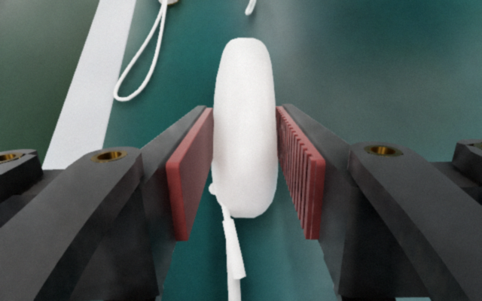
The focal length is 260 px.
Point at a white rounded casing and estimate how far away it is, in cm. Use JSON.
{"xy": [245, 112], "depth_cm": 10.3}
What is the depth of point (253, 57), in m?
0.115
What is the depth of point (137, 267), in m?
0.048
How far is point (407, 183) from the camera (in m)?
0.034
